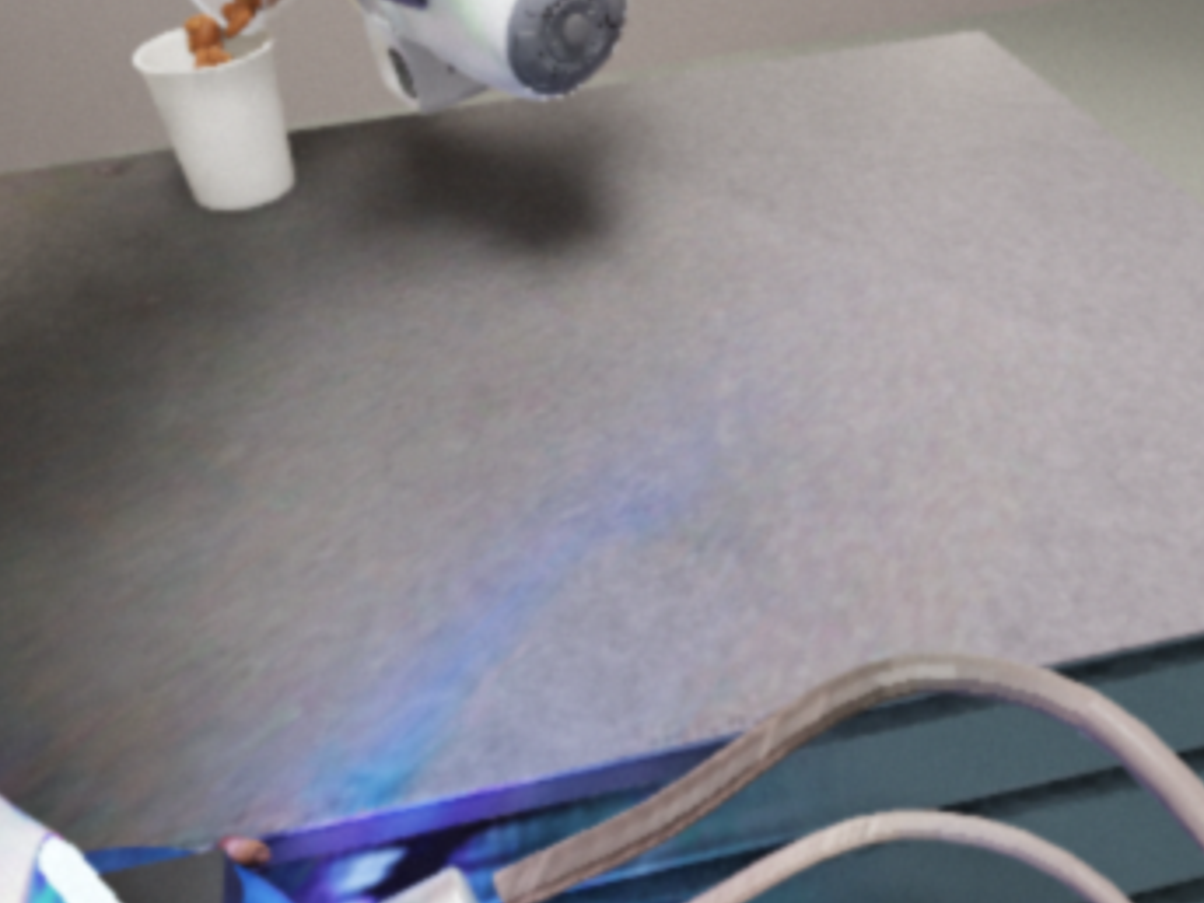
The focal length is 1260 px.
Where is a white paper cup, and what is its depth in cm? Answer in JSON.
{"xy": [236, 99], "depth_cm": 74.7}
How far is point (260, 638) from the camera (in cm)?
49.2
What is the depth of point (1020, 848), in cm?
31.8
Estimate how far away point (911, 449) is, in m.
0.558
